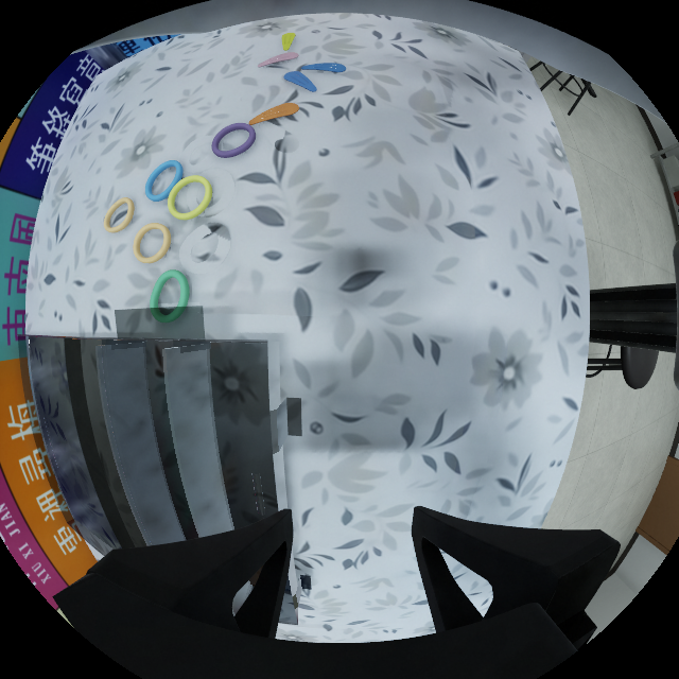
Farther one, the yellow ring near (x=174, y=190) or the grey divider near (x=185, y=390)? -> yellow ring
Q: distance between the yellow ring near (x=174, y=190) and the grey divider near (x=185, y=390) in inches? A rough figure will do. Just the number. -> 7
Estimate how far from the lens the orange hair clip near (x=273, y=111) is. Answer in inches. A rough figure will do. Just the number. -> 7
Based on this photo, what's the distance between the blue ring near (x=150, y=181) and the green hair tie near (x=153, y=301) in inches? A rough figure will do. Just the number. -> 5
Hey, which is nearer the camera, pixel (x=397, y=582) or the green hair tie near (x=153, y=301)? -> green hair tie near (x=153, y=301)
